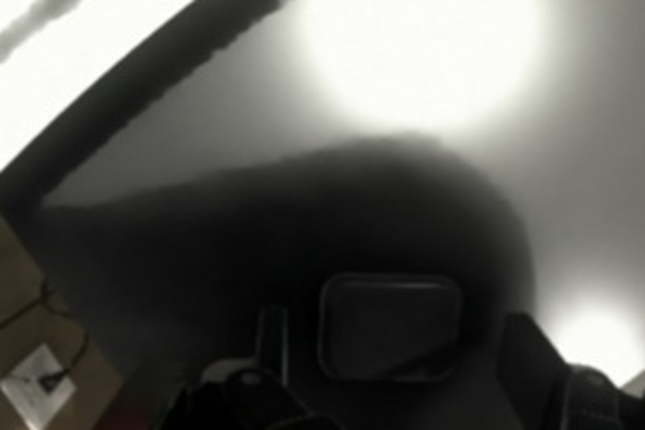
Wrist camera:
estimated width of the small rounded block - 4.2 centimeters
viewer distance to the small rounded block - 16.6 centimeters
